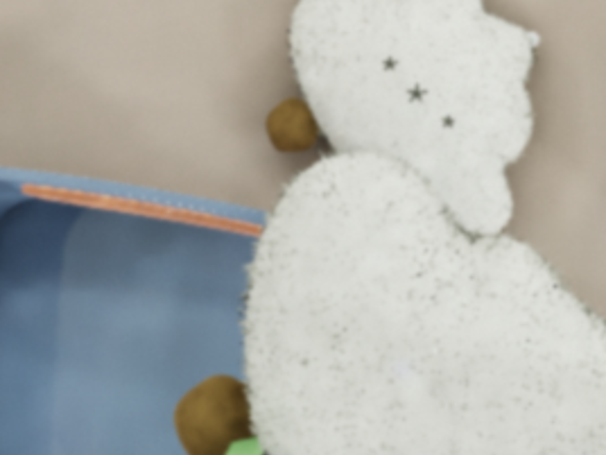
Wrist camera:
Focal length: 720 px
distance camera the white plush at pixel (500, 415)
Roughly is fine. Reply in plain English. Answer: I'd estimate 4 in.
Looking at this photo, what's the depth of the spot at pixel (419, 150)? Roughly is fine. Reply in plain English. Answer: 9 in or so.
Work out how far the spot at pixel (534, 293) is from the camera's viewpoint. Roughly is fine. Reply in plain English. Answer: The spot at pixel (534, 293) sits about 4 in away.
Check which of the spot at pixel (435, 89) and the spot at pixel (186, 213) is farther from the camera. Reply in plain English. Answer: It's the spot at pixel (435, 89).
